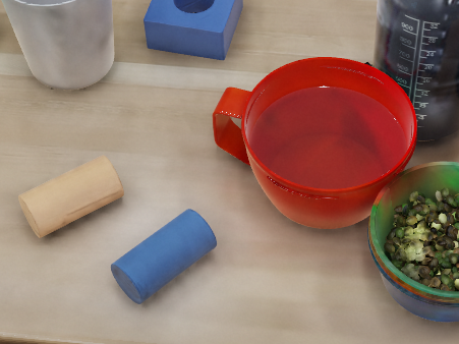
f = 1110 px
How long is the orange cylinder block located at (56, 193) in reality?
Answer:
79mm.
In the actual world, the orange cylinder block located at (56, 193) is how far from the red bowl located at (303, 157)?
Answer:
199mm.
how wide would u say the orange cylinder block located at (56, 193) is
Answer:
38mm.
